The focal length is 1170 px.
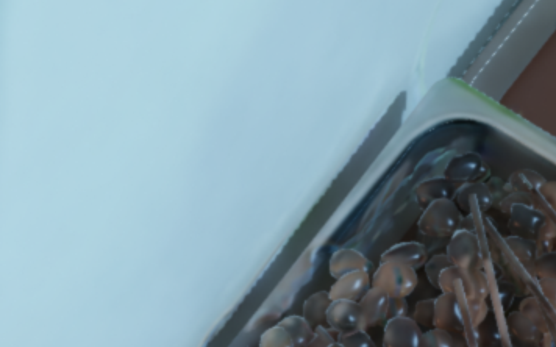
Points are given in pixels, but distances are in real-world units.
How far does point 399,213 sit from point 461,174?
70mm

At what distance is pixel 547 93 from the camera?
0.883m

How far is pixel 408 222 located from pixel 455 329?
0.162m

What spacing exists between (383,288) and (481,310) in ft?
0.208

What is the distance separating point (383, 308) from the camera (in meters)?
0.732

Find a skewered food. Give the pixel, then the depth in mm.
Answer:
(525, 185), 773 mm

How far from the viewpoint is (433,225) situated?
0.757 meters

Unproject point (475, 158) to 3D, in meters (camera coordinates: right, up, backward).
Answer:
(0.132, 0.010, -0.786)

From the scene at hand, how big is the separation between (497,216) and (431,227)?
5.4cm

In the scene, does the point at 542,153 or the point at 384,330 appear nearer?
the point at 384,330

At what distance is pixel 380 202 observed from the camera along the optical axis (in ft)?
2.622

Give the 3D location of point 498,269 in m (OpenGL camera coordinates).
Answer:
(0.137, -0.059, -0.730)

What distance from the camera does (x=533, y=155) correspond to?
2.543 feet

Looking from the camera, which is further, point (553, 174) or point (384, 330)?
point (553, 174)

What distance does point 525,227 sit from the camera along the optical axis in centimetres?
74.8

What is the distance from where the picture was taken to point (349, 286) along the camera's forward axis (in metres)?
0.742

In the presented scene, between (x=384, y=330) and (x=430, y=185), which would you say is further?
(x=430, y=185)

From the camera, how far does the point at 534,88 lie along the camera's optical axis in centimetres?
88.7
